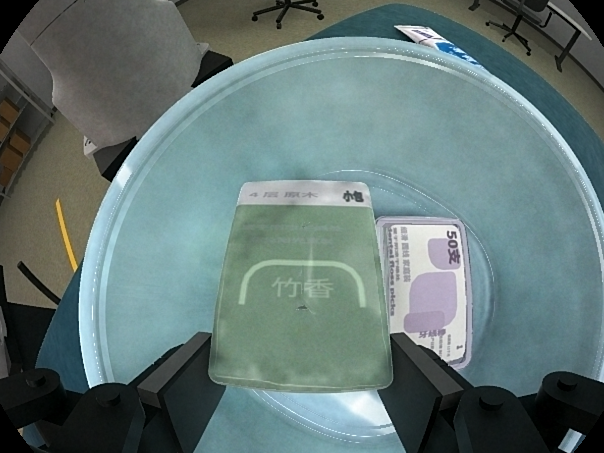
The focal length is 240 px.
Pixel (279, 306) and pixel (171, 272): how much farther off is the second one? Roughly is fine.
Answer:
Around 0.04 metres.
Pixel (217, 210) and pixel (347, 27): how much farther off is the second one? Roughly is fine.
Answer:
Around 0.11 metres.
Tell me the distance between pixel (347, 27) and pixel (332, 109). Roughly is fine.
Answer:
Around 0.22 metres.
What's the length of the vector from pixel (476, 104) to pixel (279, 306)? Roughly is fine.
Answer:
Around 0.13 metres.
